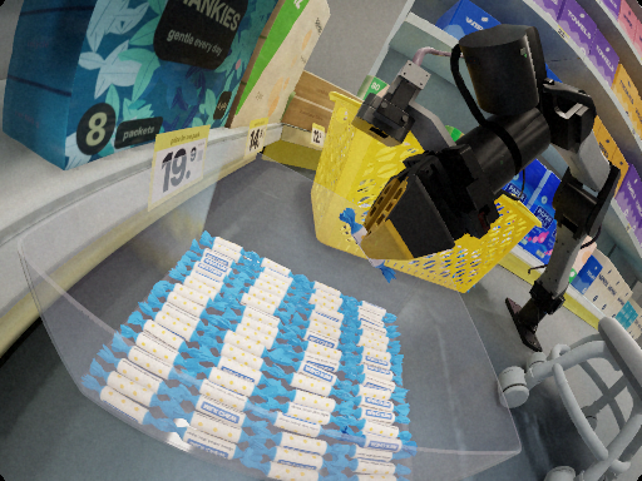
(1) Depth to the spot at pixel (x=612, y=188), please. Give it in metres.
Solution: About 0.243 metres
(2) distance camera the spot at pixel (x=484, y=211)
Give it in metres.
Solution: About 0.173 metres
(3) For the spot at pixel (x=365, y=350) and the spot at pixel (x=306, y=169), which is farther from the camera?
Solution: The spot at pixel (x=306, y=169)
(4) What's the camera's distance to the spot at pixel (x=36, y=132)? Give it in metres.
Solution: About 0.109 metres
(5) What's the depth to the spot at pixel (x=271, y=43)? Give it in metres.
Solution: About 0.327 metres
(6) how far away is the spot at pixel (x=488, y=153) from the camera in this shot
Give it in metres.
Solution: About 0.176 metres
